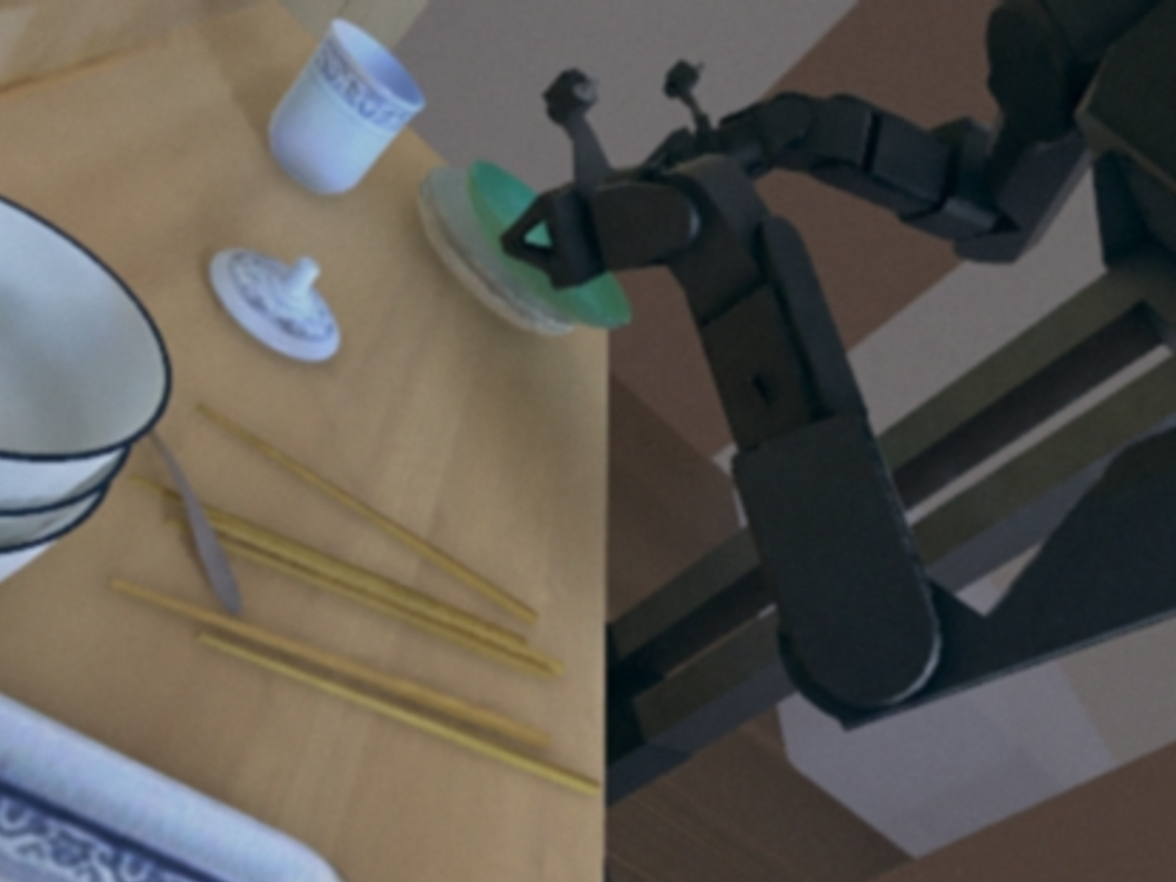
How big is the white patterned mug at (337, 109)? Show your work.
Actual size ≈ 12.6 cm
Opposite edges: (285, 170), (387, 51)
Apparent size = √((387 - 285)² + (170 - 51)²) = 157 px
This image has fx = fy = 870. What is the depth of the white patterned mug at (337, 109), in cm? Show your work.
Depth = focal length · actual size / apparent size = 870 · 12.6 / 157 = 69.8 cm
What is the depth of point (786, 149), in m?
0.89
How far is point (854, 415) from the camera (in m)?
0.50
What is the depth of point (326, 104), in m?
0.63
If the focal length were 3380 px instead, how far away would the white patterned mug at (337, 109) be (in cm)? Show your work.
Depth = focal length · actual size / apparent size = 3380 · 12.6 / 157 = 271.3 cm
